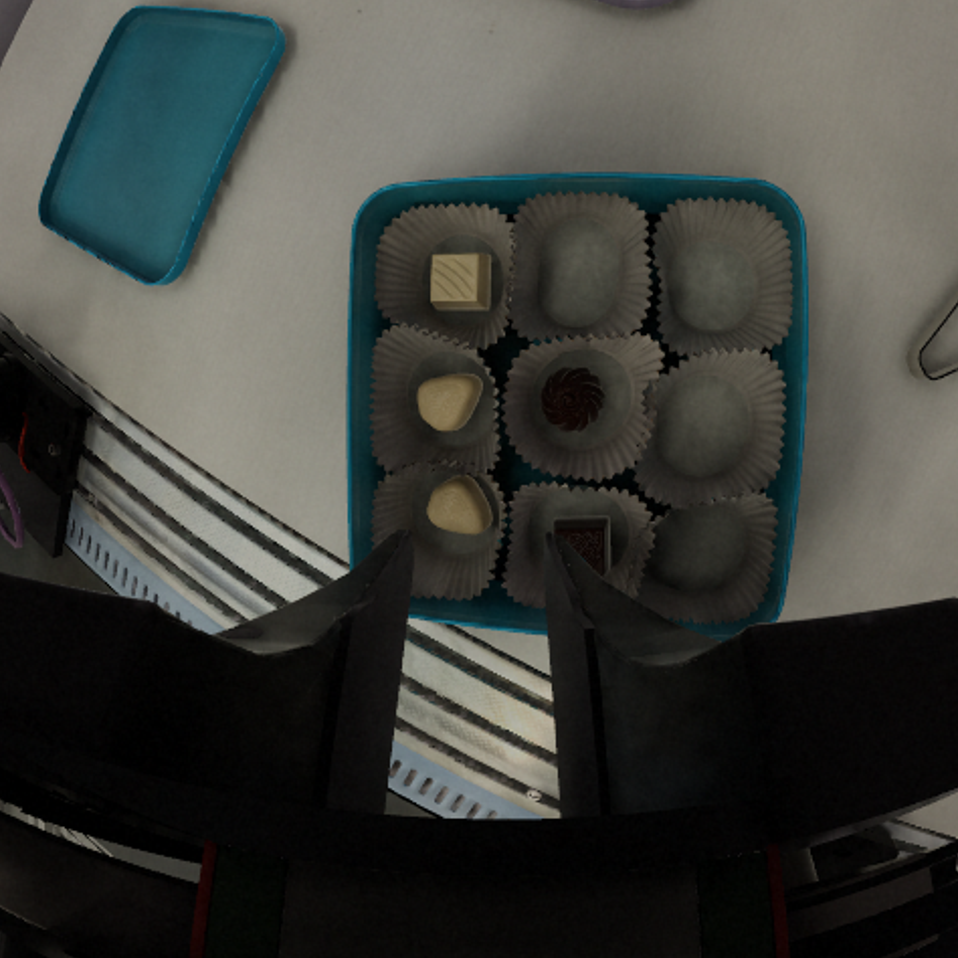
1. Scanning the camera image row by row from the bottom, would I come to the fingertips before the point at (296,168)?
Yes
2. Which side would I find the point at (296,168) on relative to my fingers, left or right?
Left
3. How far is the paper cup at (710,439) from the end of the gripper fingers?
About 157 millimetres
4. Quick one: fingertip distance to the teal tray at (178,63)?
About 386 millimetres
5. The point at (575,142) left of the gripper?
No
